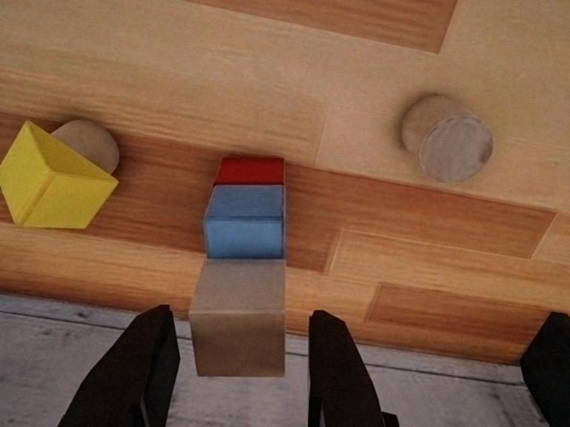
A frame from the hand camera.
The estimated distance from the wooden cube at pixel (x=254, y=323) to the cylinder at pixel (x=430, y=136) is 10 cm.
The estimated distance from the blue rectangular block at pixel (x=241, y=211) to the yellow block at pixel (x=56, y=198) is 7 cm.
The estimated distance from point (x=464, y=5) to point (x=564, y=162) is 9 cm.
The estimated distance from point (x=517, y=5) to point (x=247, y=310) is 16 cm.
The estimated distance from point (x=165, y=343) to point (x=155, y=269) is 11 cm.
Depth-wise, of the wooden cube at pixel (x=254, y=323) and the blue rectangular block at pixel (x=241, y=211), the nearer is the wooden cube.
